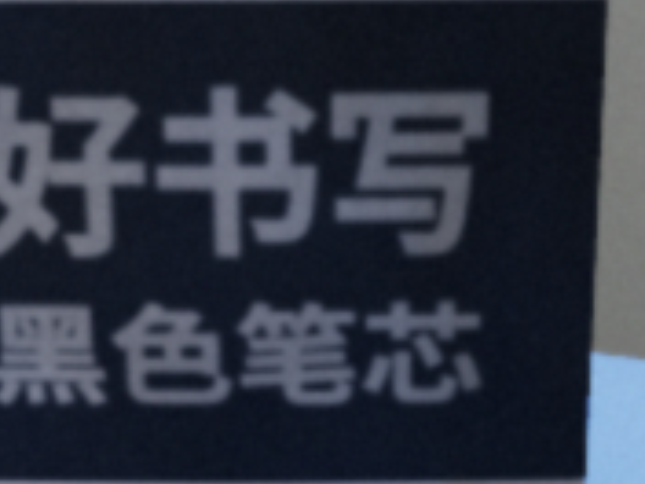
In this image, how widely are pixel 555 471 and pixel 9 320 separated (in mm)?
35

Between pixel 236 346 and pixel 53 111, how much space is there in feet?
0.060

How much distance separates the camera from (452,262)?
0.120 meters

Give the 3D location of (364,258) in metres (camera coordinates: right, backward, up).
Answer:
(0.003, -0.120, -0.001)

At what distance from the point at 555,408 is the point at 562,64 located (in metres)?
0.022

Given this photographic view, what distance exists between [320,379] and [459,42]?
0.023 m

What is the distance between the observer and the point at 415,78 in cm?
11.6

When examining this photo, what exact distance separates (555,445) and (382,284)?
0.050ft

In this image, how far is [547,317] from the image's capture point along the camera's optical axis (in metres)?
0.121

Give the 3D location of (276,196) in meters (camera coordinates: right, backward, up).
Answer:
(-0.003, -0.118, 0.003)

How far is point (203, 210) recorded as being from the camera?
119 millimetres

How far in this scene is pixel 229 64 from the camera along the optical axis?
0.380 ft

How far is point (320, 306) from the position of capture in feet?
0.396

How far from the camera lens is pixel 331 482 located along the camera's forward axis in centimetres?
12.5

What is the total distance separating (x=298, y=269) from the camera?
12.0 cm

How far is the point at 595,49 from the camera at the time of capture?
4.56 inches

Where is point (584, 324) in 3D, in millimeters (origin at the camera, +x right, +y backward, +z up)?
(16, -121, -5)
